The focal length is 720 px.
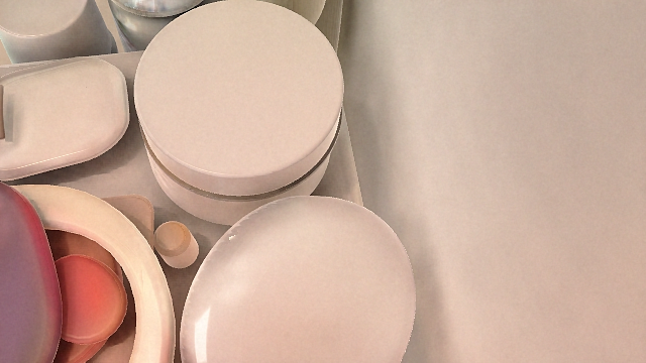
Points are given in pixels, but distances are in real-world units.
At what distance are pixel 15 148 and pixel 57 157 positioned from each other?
0.01 metres

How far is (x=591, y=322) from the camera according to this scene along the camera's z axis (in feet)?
0.37

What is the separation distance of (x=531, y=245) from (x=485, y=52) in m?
0.04

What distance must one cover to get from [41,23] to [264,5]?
9.4 cm

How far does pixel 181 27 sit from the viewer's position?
22.7cm

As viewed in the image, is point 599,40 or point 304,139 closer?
point 599,40

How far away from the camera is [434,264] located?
0.21m

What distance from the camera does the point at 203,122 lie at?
0.700ft

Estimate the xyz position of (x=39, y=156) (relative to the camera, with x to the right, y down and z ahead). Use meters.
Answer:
(-0.093, -0.008, 0.239)

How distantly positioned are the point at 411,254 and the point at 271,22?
88mm

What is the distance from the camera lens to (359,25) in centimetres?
27.7

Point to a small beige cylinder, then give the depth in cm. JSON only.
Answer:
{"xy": [177, 236], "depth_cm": 22.7}

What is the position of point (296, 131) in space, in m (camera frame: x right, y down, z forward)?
(-0.008, -0.015, 0.214)

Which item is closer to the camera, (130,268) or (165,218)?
(130,268)

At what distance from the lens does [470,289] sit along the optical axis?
17.7cm

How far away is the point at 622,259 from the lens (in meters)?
0.10

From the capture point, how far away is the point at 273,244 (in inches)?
8.23

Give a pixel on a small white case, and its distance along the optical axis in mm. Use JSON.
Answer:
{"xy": [60, 109], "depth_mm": 247}

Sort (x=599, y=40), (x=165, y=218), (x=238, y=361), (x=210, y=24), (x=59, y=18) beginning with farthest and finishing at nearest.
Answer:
(x=59, y=18), (x=165, y=218), (x=210, y=24), (x=238, y=361), (x=599, y=40)
